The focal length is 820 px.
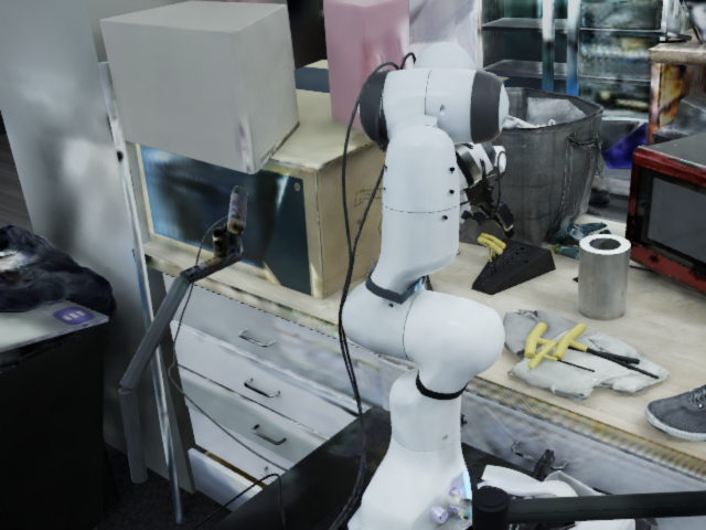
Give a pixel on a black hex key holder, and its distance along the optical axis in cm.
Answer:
(522,269), 188.3 cm

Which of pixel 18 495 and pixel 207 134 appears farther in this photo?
pixel 18 495

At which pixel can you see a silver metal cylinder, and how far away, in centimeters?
[606,275], 165.9 centimeters

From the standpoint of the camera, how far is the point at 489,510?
933mm

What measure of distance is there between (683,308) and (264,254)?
0.952 metres

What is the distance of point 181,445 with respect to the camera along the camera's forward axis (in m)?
2.574

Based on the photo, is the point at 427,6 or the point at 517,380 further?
the point at 427,6

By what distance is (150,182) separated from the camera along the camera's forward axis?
7.237 ft

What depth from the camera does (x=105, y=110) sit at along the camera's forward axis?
213.7 centimetres

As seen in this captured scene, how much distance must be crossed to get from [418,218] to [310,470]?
24.87 inches

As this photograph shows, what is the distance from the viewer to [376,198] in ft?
6.386

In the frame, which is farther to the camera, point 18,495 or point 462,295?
point 18,495

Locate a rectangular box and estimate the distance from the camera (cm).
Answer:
(164, 61), 181.0 cm

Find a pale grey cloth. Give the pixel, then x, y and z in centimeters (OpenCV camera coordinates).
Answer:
(559, 372), at (37.6, 19.6, 149.1)

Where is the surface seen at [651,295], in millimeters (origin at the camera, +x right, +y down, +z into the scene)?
(650, 66, 1786)

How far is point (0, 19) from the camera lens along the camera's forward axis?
91.00 inches

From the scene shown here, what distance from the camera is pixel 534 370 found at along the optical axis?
1.510 metres

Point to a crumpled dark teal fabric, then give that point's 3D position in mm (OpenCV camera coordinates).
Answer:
(579, 233), at (551, -76, 1993)

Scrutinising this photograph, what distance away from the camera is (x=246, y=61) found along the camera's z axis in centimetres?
167.0

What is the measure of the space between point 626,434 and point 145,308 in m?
1.356

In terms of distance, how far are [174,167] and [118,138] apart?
0.154 meters

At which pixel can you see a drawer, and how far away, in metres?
(316, 401), 1.947 metres

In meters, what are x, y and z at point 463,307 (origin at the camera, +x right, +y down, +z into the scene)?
(0.159, 0.061, 1.173)
